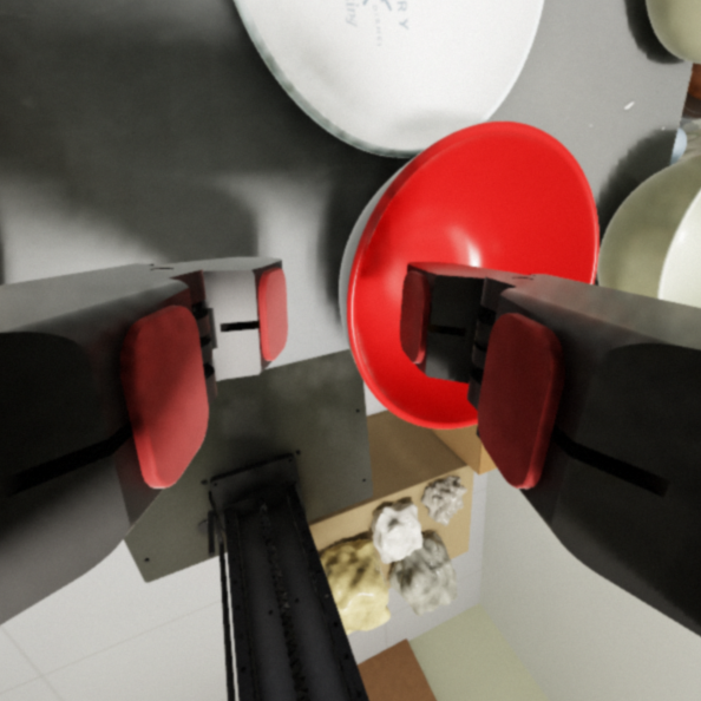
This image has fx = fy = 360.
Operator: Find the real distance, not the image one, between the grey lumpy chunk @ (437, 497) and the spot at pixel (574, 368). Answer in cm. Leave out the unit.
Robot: 98.3
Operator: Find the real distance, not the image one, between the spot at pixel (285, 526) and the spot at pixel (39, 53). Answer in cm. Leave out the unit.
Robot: 68.2
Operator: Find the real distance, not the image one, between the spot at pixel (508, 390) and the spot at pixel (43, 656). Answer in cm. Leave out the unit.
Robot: 178.0
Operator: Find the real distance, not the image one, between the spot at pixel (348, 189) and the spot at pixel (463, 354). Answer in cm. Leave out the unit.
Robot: 14.9
